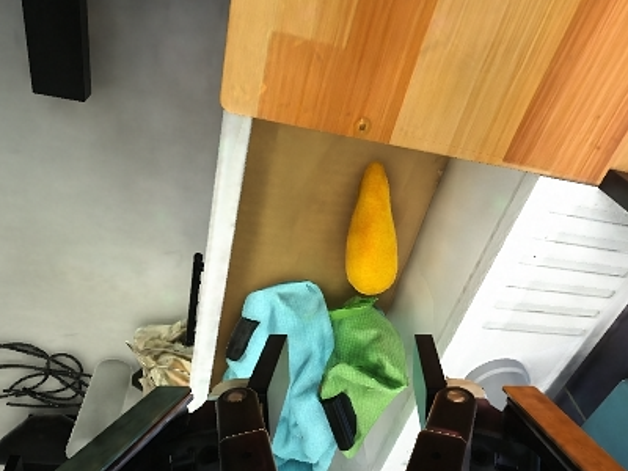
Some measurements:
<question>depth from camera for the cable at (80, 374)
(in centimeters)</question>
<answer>roughly 108.5 centimeters</answer>
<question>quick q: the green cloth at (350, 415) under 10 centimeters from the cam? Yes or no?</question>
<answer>no</answer>
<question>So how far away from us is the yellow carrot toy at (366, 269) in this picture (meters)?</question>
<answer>roughly 0.335 meters</answer>
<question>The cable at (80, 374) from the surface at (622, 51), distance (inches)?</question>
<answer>roughly 46.0 inches</answer>
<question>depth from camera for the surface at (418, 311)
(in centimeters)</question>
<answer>roughly 36.0 centimeters</answer>
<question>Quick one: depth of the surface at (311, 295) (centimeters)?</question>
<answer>roughly 36.4 centimeters</answer>
